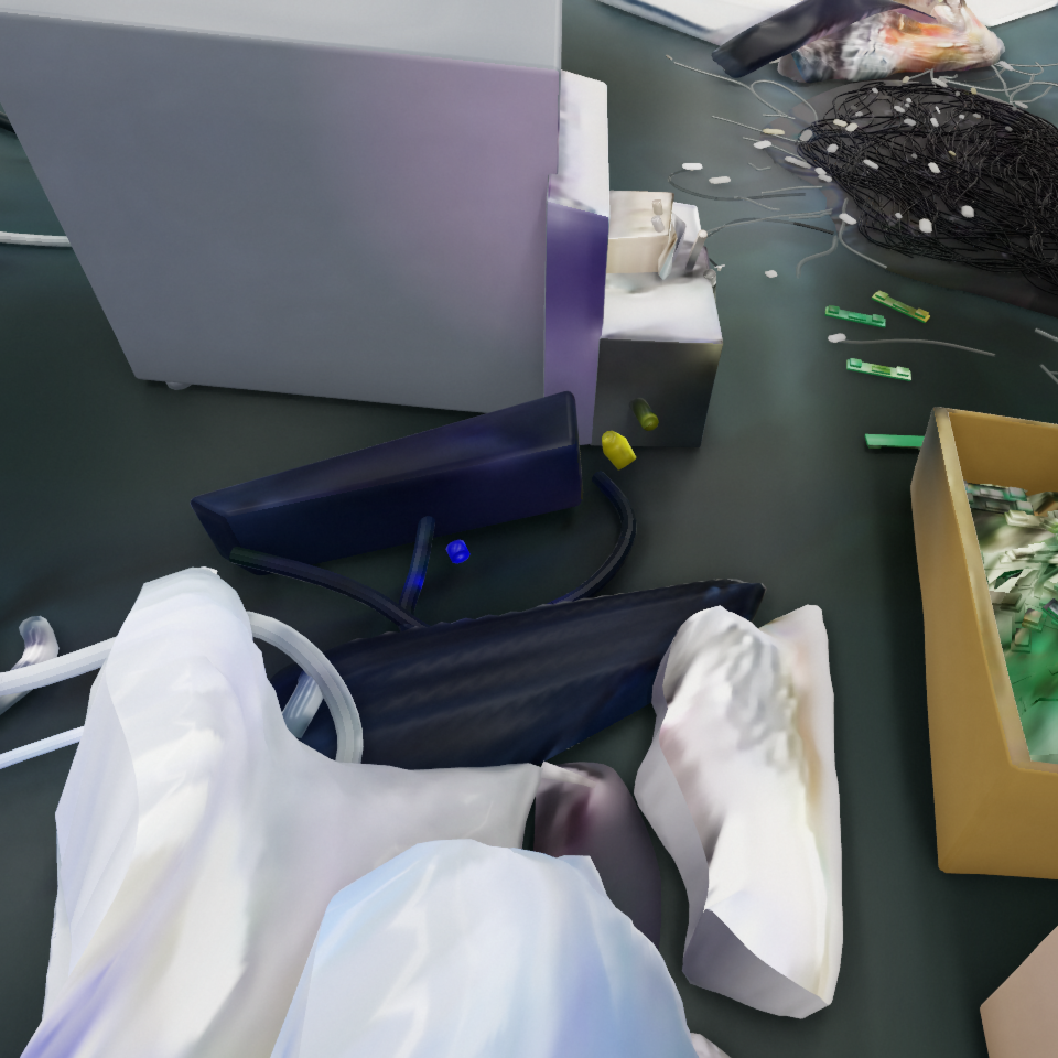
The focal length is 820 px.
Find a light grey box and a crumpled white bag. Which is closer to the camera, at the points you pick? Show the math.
Light grey box: at (325, 268), depth ≈ 38.9 cm
Crumpled white bag: at (755, 781), depth ≈ 30.8 cm
Comparison: 30.8 < 38.9
Closer to the camera: crumpled white bag
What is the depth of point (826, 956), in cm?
27.7
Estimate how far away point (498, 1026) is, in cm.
13.6
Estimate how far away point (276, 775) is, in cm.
22.7
